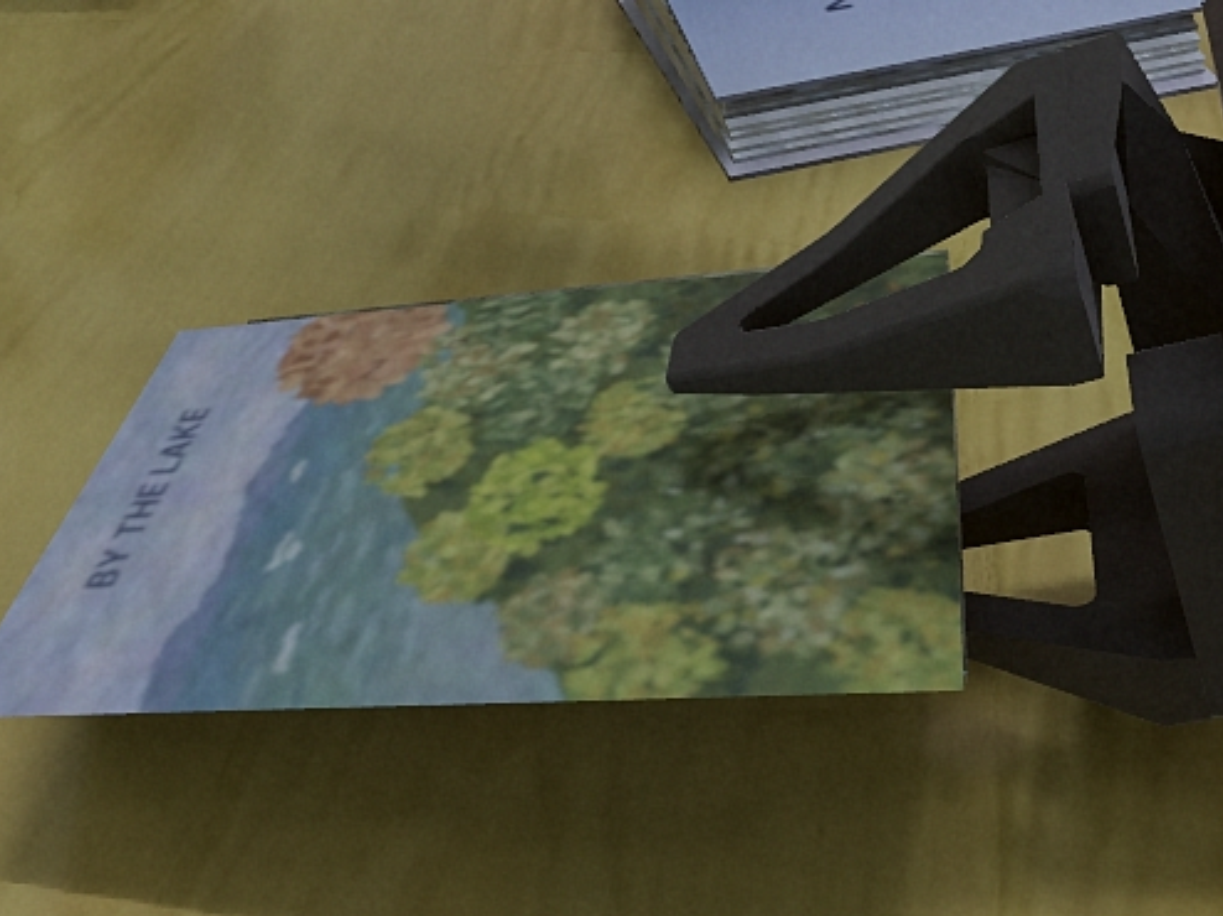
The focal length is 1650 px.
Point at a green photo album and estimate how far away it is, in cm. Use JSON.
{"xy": [625, 501], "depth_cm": 30.0}
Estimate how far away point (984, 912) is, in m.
0.295
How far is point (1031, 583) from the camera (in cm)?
35.0
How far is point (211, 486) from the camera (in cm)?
33.6
